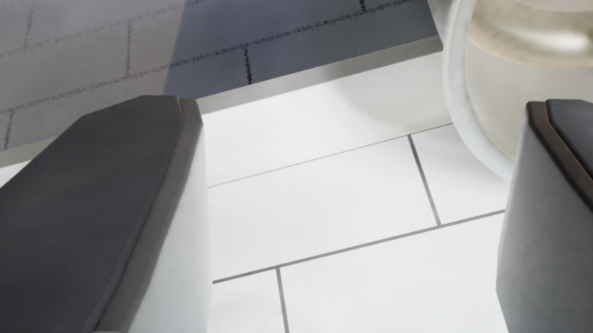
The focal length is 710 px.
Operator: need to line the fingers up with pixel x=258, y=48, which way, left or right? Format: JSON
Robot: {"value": "left"}
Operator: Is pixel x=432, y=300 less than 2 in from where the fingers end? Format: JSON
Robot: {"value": false}
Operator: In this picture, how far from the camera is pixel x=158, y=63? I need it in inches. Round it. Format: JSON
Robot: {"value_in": 7}
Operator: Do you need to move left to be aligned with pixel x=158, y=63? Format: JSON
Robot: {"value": true}
